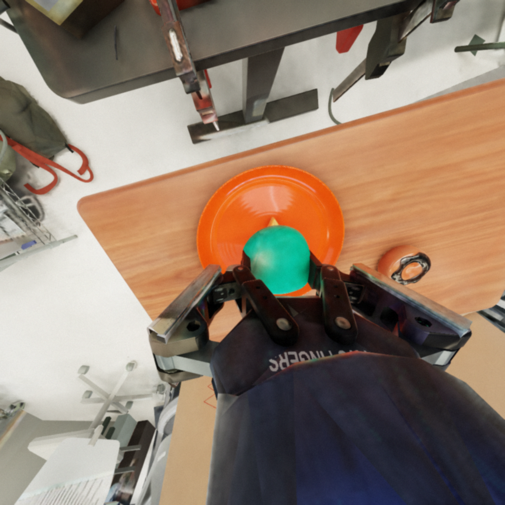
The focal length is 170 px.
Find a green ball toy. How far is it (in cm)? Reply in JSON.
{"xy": [277, 268], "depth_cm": 13.2}
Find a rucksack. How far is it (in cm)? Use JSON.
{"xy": [35, 138], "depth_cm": 73.2}
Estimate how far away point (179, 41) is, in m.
0.15
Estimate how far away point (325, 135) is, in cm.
18.7
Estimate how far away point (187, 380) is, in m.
0.36
